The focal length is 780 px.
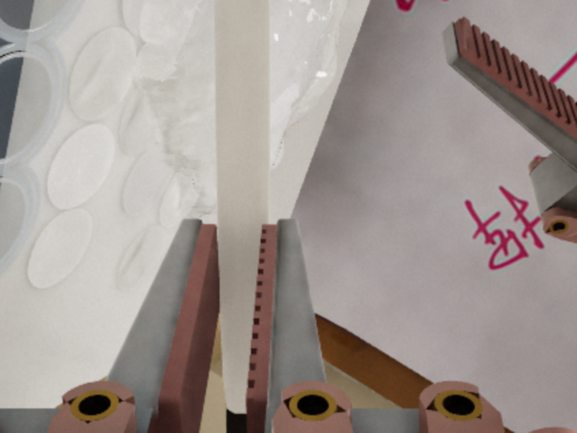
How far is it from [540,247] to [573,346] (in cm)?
11.4

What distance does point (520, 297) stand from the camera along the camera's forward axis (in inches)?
33.82

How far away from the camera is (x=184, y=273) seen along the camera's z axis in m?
0.14

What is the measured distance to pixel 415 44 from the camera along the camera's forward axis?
2.822 ft

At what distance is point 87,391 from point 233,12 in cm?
8.9

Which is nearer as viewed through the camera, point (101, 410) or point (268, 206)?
point (101, 410)

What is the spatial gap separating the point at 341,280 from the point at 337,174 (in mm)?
136

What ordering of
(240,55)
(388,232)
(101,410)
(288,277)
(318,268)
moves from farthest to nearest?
(318,268)
(388,232)
(240,55)
(288,277)
(101,410)

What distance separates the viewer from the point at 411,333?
94.0cm

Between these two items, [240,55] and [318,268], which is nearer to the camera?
[240,55]

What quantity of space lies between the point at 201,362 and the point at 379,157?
79.5cm

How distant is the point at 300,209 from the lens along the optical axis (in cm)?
98.4

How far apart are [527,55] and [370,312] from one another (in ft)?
1.18

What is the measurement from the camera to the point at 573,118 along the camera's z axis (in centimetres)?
23.3

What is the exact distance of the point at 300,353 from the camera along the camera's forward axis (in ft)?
0.38

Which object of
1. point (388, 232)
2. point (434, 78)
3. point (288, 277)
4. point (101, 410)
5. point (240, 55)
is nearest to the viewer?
point (101, 410)

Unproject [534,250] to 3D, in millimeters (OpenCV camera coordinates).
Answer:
(267, 37, 840)

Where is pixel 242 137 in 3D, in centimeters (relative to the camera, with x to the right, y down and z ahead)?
(-1.0, -1.6, 16.1)

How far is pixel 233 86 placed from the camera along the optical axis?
16.1 centimetres

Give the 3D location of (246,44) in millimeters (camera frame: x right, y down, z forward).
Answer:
(-9, -35, 161)

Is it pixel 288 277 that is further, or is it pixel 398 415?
pixel 288 277

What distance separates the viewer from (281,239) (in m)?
0.15

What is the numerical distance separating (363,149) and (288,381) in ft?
2.70
